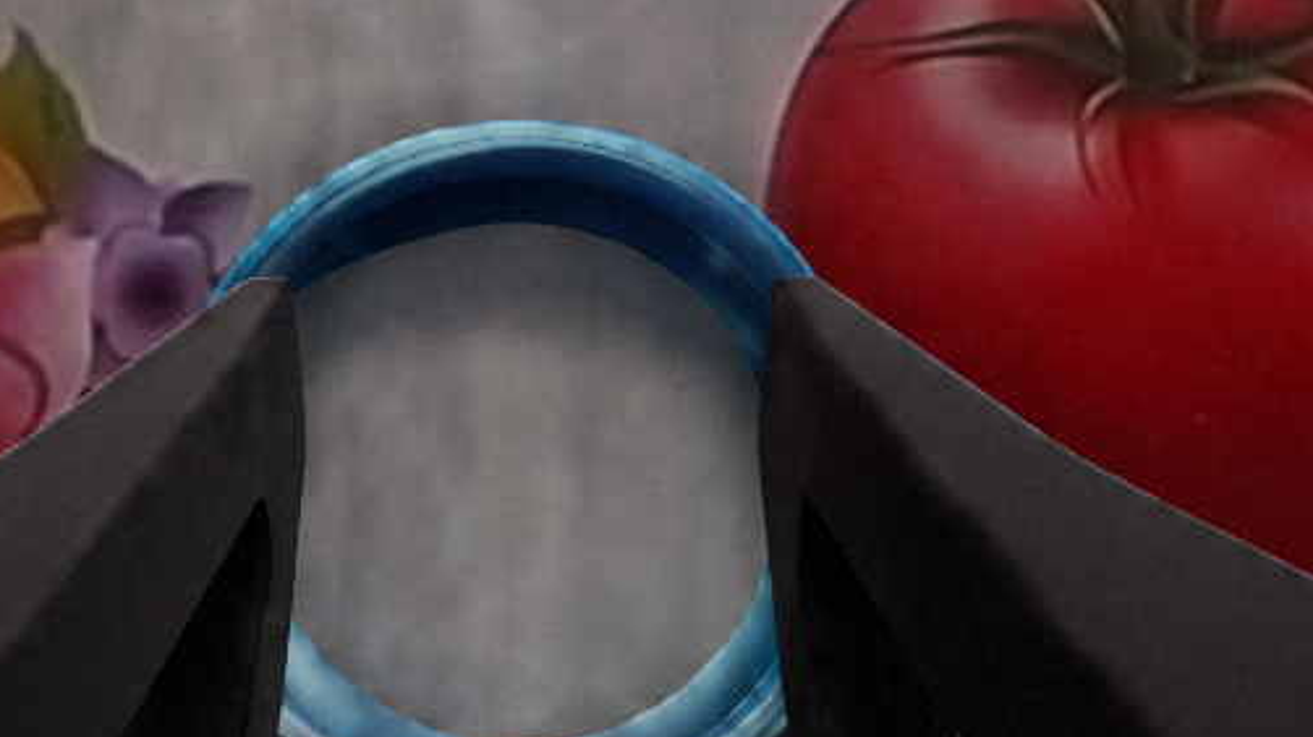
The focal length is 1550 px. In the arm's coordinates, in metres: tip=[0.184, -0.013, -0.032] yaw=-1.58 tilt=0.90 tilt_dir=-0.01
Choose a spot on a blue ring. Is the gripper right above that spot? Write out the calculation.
Blue ring: at (391, 197)
Spot straight below the gripper: (529, 436)
Error right in the image ≈ -0.012 m
Error up in the image ≈ 0.021 m
Image right, in the arm's axes = (cos(yaw), sin(yaw)) = (cos(-1.58), sin(-1.58)) = (-0.009, -1.000)
Image up, in the arm's axes = (-sin(yaw), cos(yaw)) = (1.000, -0.009)
Move = error right × image right + error up × image up = -0.012 × (-0.009, -1.000) + 0.021 × (1.000, -0.009) = (0.021, 0.012) m
Target = tip + move = (0.184, -0.013) + (0.021, 0.012) = (0.205, -0.001) m
Length of the move = √(0.021² + 0.012²) = 0.024 m
Lined up (within 0.02 m)? 0.024 ≥ 0.02, so no
